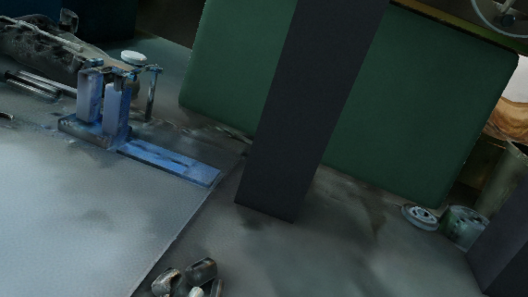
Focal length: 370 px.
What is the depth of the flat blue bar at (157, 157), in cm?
84.3
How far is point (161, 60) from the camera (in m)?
1.469
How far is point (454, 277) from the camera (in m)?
0.854
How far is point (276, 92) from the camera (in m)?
0.678
